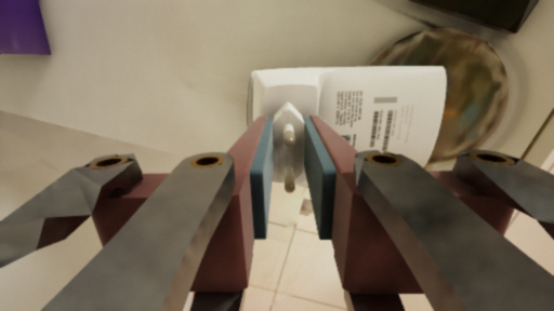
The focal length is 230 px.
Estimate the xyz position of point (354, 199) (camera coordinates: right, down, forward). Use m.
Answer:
(0.013, 0.007, 0.039)

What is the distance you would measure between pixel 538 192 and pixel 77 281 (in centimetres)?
5.3

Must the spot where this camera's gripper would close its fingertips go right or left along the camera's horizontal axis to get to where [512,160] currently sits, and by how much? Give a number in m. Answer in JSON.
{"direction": "right", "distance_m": 0.035}

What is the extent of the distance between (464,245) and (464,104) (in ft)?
0.598

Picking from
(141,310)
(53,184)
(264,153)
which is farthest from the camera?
(264,153)

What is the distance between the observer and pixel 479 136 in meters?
0.165

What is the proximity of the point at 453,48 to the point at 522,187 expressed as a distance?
159mm

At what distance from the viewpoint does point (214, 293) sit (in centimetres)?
4.7

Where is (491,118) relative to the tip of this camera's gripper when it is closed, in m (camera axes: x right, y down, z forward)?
(0.143, -0.018, 0.052)

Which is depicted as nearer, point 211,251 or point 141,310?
point 141,310

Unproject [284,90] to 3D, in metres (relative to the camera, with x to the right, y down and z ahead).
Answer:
(0.003, -0.030, 0.108)

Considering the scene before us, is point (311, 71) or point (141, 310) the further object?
point (311, 71)

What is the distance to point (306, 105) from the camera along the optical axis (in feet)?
0.361

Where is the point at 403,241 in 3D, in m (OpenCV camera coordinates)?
(0.014, 0.009, 0.025)

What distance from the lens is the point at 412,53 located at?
5.98 inches

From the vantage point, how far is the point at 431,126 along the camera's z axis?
0.132 metres

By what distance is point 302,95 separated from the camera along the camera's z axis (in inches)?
4.27

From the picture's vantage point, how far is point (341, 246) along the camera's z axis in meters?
0.048

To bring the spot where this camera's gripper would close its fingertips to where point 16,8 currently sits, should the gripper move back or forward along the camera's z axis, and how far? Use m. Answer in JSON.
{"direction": "forward", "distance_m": 0.049}

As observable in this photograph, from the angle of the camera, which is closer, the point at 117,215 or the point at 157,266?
the point at 157,266

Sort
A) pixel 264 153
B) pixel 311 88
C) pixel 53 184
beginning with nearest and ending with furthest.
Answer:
pixel 53 184 < pixel 264 153 < pixel 311 88

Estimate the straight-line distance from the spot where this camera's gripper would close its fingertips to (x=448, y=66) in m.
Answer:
0.127

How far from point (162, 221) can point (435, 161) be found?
199 mm

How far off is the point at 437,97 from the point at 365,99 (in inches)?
1.60

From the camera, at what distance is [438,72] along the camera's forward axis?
0.413ft

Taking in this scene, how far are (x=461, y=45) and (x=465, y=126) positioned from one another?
0.055m

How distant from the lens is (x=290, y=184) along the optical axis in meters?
0.085
